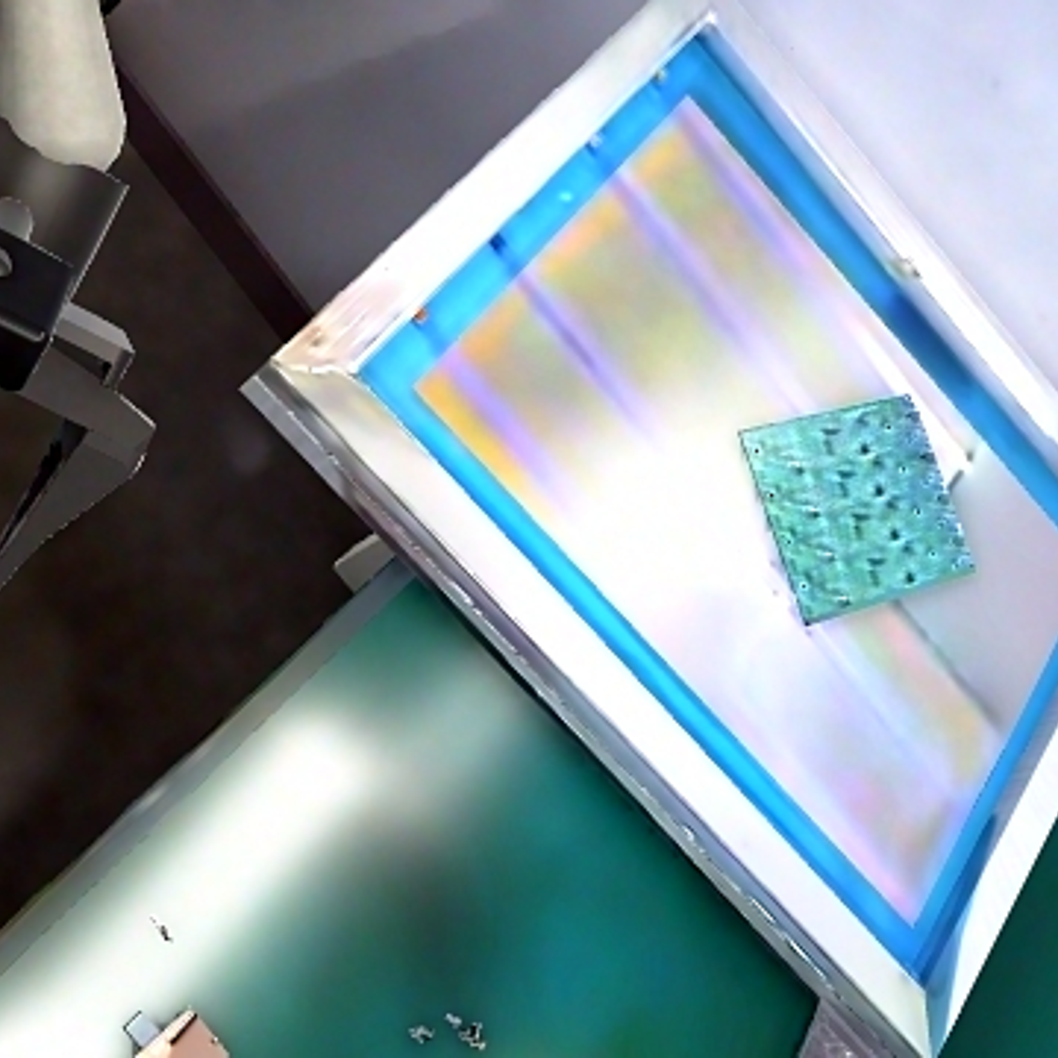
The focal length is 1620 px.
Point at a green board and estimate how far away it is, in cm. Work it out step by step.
Position in the image: (839, 459)
Opposite edges: (826, 411), (890, 599)
Size in the image = sqrt((890 - 826)**2 + (599 - 411)**2) = 199 px
Actual size ~ 11.9 cm
Distance = focal length * actual size / size in the image = 1620 * 11.9 / 199 = 96.9 cm
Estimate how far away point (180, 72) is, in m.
1.54
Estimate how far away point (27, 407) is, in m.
1.53
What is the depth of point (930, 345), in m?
1.04
